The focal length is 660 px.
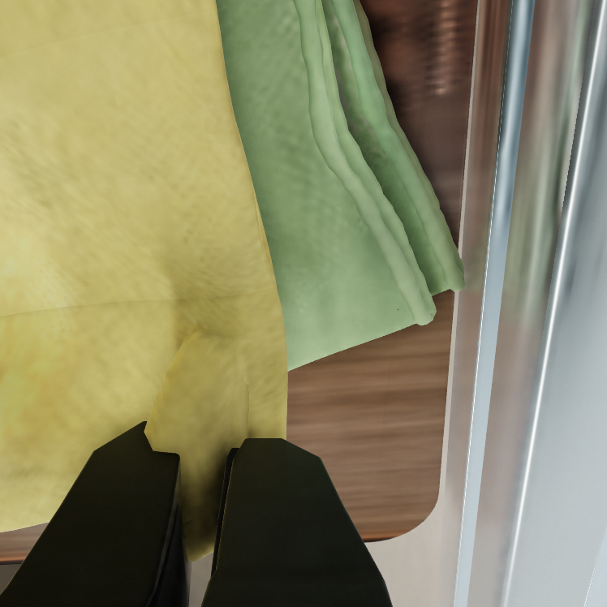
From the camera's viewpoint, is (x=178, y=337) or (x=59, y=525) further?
(x=178, y=337)

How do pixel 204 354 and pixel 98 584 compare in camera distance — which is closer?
pixel 98 584

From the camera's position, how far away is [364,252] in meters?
0.11

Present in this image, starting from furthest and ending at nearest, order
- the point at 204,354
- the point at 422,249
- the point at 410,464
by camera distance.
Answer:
1. the point at 410,464
2. the point at 422,249
3. the point at 204,354

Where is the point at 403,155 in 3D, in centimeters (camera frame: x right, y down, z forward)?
(1.6, -2.3, 10.7)

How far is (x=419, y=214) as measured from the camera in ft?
0.37

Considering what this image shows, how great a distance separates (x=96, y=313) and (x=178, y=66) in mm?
42

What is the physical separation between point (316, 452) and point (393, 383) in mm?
24

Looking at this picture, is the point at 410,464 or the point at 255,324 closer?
the point at 255,324

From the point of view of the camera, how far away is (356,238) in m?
0.11

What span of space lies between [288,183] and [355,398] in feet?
0.17

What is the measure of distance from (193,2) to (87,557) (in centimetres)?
5.7

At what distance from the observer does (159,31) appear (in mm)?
69

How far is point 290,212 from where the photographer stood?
10.5 centimetres

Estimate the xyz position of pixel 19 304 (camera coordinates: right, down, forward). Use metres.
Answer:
(-0.044, 0.000, 0.101)

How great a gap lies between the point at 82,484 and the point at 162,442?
0.035 ft

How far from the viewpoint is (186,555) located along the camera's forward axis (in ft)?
0.28

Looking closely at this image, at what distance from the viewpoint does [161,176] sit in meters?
0.08

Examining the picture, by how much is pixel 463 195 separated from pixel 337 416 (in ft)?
0.47

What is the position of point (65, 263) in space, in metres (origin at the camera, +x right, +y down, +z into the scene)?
(-0.035, -0.006, 0.095)

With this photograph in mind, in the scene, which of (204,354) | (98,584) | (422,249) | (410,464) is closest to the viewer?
(98,584)

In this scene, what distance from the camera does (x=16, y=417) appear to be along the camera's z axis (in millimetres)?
97

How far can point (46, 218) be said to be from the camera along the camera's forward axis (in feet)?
0.30
